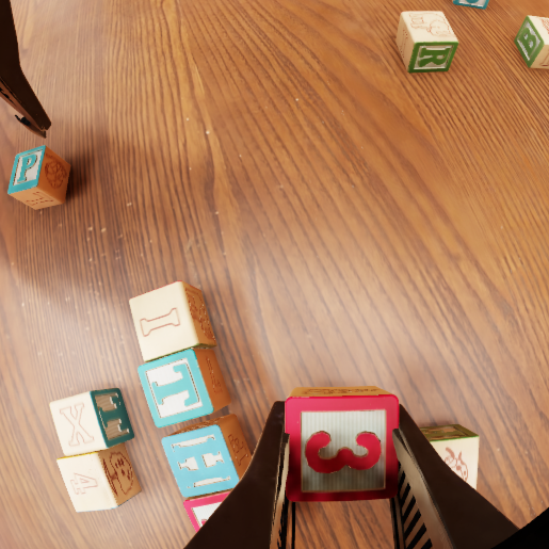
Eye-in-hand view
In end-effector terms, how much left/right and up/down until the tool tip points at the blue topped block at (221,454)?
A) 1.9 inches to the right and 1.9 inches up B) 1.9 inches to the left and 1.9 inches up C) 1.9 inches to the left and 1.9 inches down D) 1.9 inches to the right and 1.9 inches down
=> C
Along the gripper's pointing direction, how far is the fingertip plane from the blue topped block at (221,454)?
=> 0.5 inches
